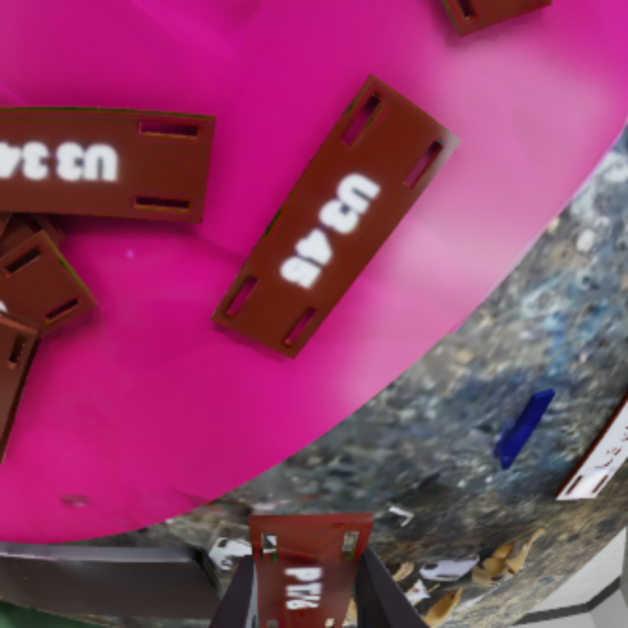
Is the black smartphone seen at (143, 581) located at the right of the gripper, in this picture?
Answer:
No
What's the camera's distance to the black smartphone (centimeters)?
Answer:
~22.1 cm
